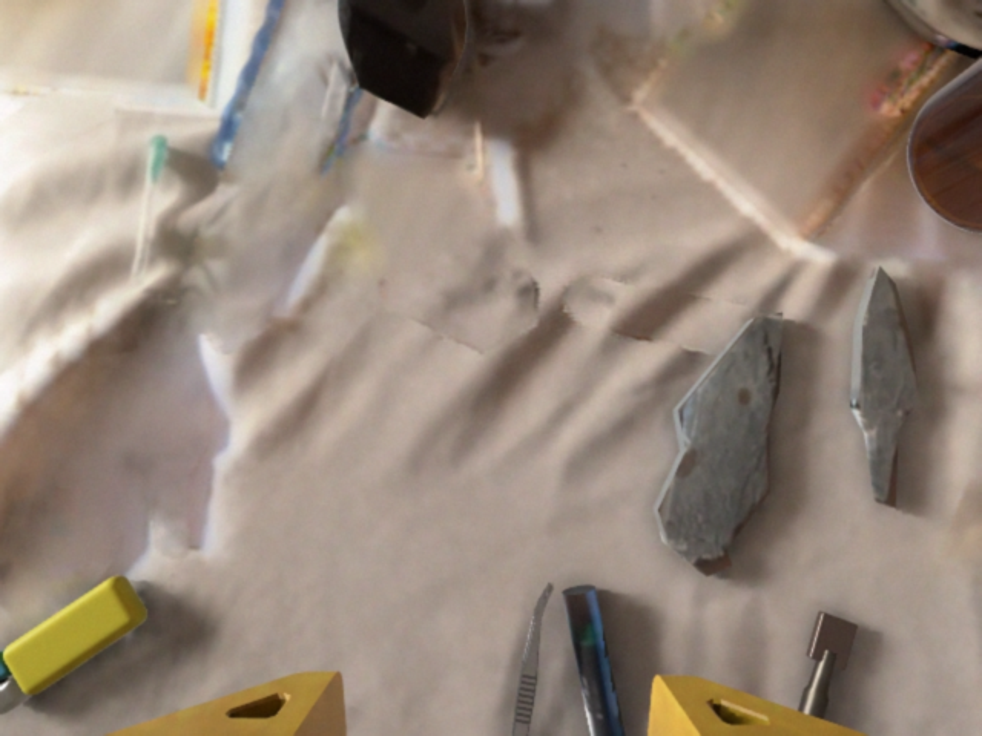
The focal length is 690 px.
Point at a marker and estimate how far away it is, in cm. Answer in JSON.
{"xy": [586, 643], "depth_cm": 25.4}
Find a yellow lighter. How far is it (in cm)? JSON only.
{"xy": [40, 653], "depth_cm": 25.3}
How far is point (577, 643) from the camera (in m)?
0.256
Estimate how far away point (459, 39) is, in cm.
26.7
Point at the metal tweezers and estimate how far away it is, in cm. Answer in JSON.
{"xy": [530, 683], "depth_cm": 25.8}
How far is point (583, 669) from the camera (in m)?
0.255
